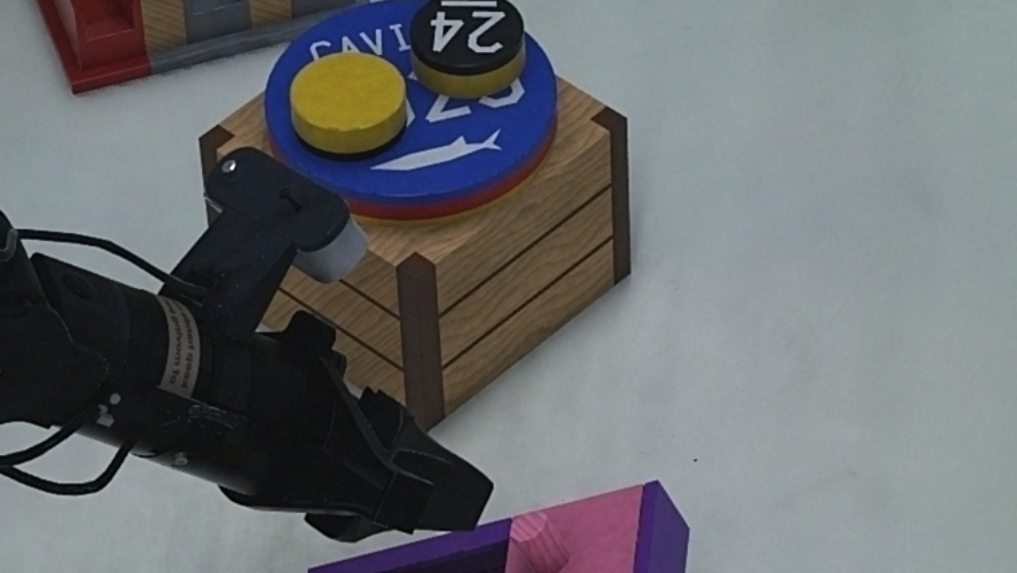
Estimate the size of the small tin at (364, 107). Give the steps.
Actual span ≈ 5.0 cm
Endpoints: (290, 107), (406, 107)
Apparent span = 406 - 290 = 116 px
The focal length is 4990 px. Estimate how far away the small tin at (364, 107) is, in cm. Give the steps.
Depth = focal length × actual span / apparent span = 4990 × 5.0 / 116 = 215.1 cm
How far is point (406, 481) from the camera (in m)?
1.794
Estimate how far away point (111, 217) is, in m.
2.304
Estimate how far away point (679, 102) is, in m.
2.337
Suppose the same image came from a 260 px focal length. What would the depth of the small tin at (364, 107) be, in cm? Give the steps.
Depth = focal length × actual span / apparent span = 260 × 5.0 / 116 = 11.2 cm
